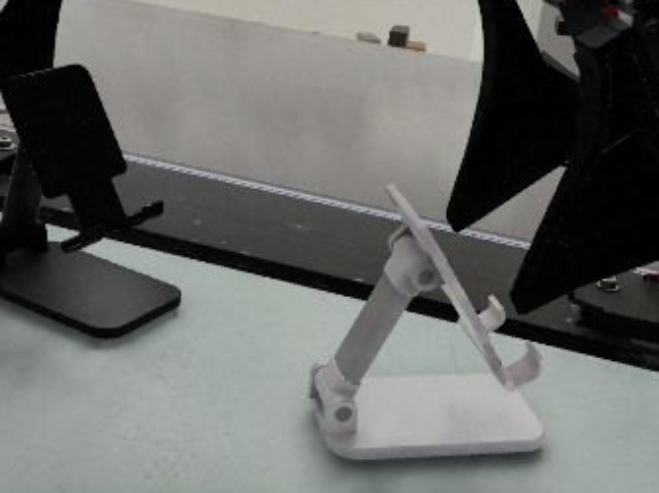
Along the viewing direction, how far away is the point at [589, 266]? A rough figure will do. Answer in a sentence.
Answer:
The point at [589, 266] has a depth from the camera of 18 inches.
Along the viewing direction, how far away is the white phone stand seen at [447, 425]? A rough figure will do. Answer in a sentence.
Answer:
The white phone stand seen at [447, 425] has a depth from the camera of 20 inches.
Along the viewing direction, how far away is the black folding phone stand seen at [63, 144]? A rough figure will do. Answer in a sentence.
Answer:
The black folding phone stand seen at [63, 144] has a depth from the camera of 23 inches.
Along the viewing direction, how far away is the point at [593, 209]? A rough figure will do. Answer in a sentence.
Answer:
The point at [593, 209] has a depth from the camera of 17 inches.
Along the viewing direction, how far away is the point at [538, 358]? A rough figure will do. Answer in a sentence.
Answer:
The point at [538, 358] has a depth from the camera of 19 inches.
